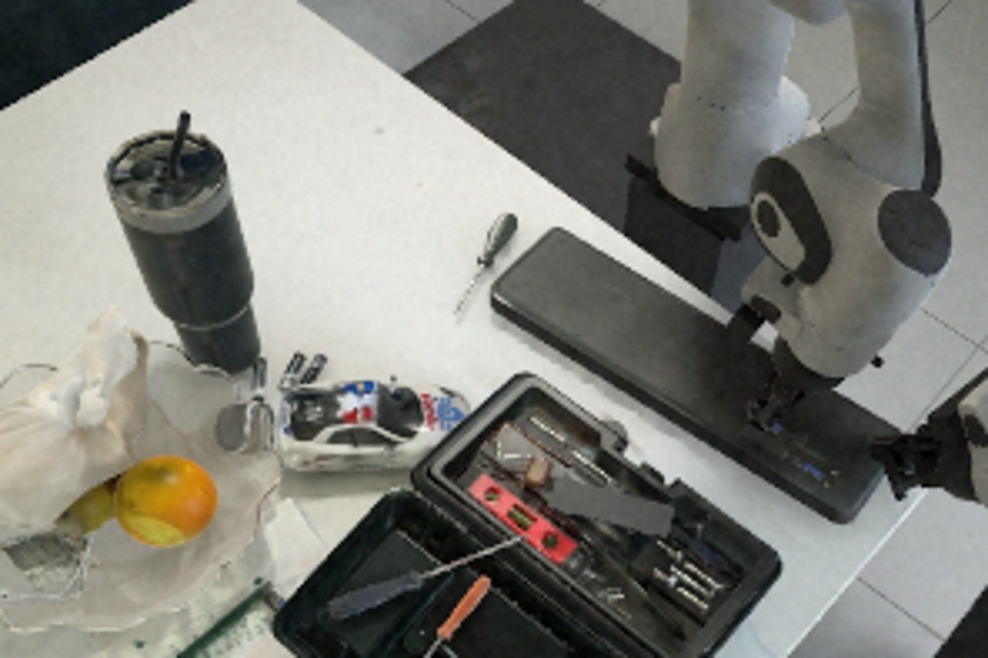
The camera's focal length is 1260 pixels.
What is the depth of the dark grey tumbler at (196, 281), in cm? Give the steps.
Physical size ≈ 9.4 cm
Edges: (150, 294), (252, 267)
Size in the image = √((252 - 150)² + (294 - 267)²) = 106 px
Distance from the camera = focal length × physical size / size in the image = 1260 × 9.4 / 106 = 111.7 cm
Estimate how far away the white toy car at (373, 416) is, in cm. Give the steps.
Physical size ≈ 8.4 cm
Edges: (373, 380), (373, 466)
Size in the image = 466 - 380 = 86 px
Distance from the camera = focal length × physical size / size in the image = 1260 × 8.4 / 86 = 123.1 cm
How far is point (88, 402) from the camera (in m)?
1.08
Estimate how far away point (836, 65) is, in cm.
283.8
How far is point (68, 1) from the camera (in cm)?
169.4
